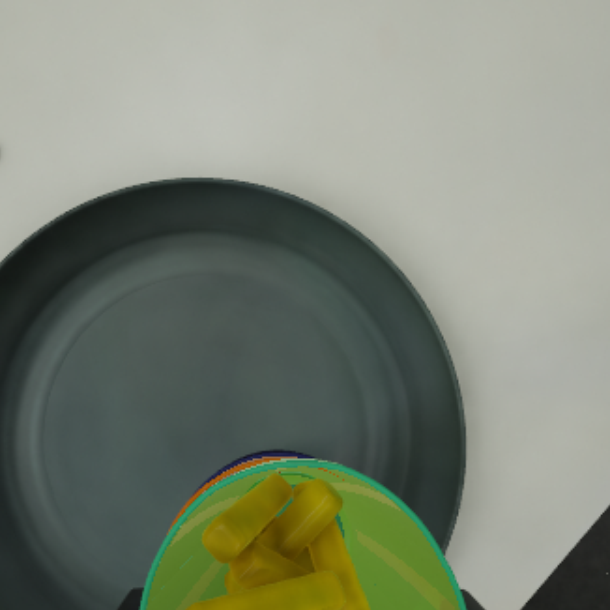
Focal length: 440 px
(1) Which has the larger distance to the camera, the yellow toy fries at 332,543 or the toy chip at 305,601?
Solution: the yellow toy fries
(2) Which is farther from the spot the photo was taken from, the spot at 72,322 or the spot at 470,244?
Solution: the spot at 470,244
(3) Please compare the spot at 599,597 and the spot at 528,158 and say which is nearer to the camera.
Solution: the spot at 528,158
